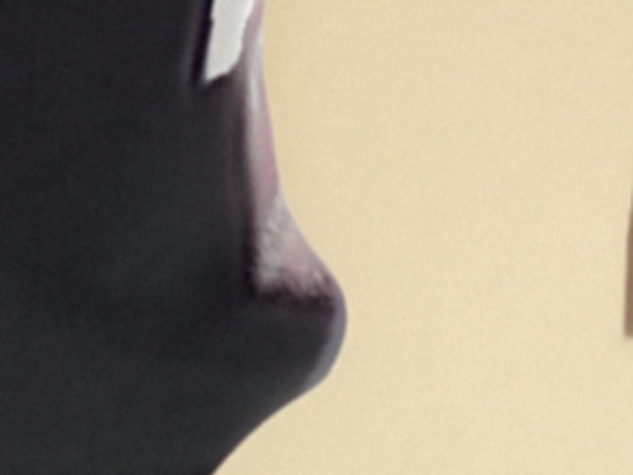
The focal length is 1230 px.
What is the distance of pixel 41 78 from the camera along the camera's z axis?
206mm

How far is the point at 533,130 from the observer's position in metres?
0.44

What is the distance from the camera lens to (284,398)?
10.98 inches

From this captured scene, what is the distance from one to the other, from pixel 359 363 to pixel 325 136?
0.247 ft

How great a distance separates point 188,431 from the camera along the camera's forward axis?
0.855 feet

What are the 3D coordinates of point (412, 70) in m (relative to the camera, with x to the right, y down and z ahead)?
(0.029, -0.052, 0.376)

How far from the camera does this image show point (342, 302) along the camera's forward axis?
286 mm

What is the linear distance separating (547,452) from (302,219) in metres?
0.19

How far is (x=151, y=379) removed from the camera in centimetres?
25.0

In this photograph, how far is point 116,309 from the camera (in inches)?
9.35

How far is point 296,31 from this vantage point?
33.2 centimetres

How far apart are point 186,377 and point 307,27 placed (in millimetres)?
120

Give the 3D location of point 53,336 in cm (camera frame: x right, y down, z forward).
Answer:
(-4.8, 1.8, 22.8)

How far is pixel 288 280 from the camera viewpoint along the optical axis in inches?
10.67

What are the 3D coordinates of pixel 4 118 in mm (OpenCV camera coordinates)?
(-52, -20, 204)
